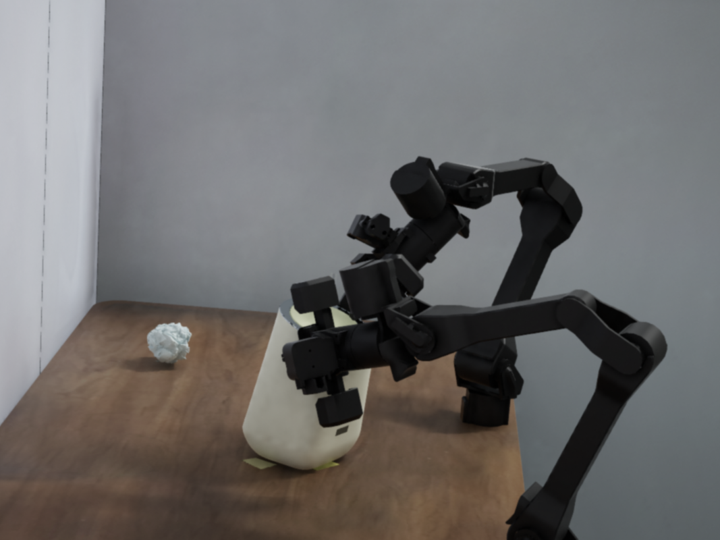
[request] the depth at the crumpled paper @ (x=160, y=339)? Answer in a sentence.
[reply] I'd estimate 2.68 meters.
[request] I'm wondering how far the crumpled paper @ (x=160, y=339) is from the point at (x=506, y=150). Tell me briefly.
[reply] About 0.71 meters, straight-line.
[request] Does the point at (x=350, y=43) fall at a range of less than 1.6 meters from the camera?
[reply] no
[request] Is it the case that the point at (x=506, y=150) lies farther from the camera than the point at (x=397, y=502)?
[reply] yes
